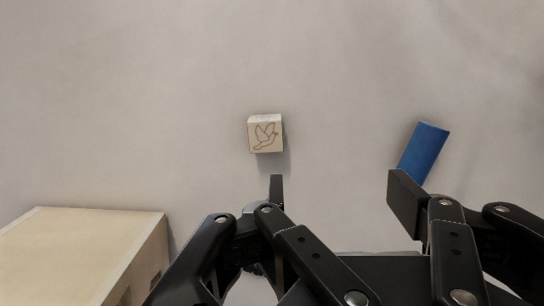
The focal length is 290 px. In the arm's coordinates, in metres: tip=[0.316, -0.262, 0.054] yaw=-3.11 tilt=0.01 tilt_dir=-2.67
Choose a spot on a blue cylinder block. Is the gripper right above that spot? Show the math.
Blue cylinder block: at (417, 164)
Going straight down, the gripper lands at: (309, 131)
Offset right in the picture ≈ 0.096 m
Offset up in the picture ≈ -0.029 m
Picture right, in the arm's axes = (cos(yaw), sin(yaw)) = (cos(-3.11), sin(-3.11)) = (-1.000, -0.032)
Picture up, in the arm's axes = (-sin(yaw), cos(yaw)) = (0.032, -1.000)
Move = offset right × picture right + offset up × picture up = 0.096 × (-1.000, -0.032) + (-0.029) × (0.032, -1.000) = (-0.097, 0.026) m
New position = tip + move = (0.316, -0.262) + (-0.097, 0.026) = (0.219, -0.236) m
Distance to move = √((-0.097)² + 0.026²) = 0.100 m
Lined up (within 0.02 m)? 0.100 ≥ 0.02, so no
